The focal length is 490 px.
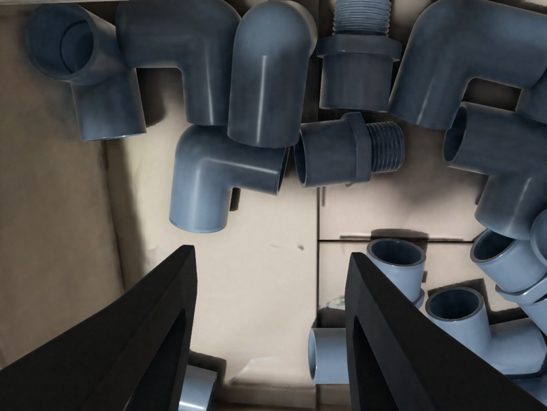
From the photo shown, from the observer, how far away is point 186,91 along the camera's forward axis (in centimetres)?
18.7

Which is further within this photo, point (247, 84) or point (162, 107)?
point (162, 107)

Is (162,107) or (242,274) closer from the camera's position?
(162,107)

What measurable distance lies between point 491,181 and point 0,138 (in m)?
0.182

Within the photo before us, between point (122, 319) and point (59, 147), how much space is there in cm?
13.8

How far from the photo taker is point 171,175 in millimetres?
225

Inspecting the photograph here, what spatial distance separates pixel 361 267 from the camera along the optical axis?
10.2 centimetres

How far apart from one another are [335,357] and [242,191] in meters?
0.088

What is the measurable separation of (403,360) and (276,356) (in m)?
0.197

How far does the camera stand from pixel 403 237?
22.9 centimetres

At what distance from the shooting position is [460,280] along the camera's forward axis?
23.5 centimetres

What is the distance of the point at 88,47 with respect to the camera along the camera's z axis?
0.201 metres

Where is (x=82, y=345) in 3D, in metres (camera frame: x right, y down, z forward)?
(-0.027, 0.019, 0.068)

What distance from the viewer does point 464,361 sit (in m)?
0.068

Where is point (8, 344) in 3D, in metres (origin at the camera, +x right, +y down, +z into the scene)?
(-0.090, 0.047, 0.165)

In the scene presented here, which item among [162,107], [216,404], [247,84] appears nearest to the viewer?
[247,84]

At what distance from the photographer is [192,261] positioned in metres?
0.112
